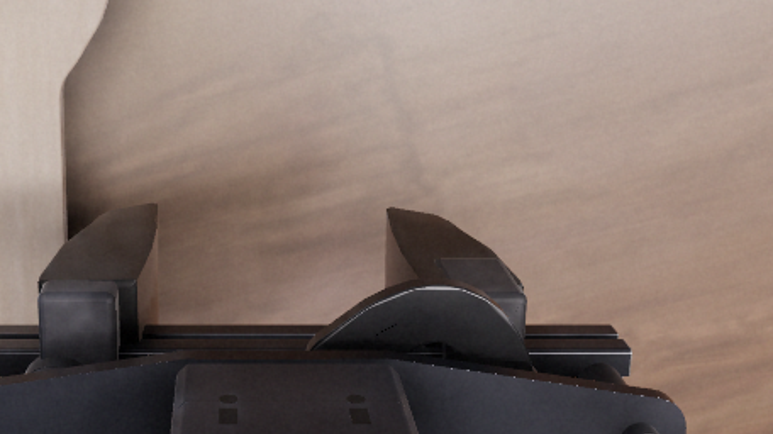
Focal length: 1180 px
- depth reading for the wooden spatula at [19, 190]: 24.6 cm
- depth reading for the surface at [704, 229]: 26.4 cm
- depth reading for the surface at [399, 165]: 25.7 cm
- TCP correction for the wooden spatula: Left: 5.1 cm, then up: 0.4 cm
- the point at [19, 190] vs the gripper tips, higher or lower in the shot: Higher
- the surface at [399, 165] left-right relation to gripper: Right
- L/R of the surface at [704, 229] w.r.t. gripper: Right
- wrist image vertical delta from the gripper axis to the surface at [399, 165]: Up: 0.6 cm
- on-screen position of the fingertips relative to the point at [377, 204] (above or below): Below
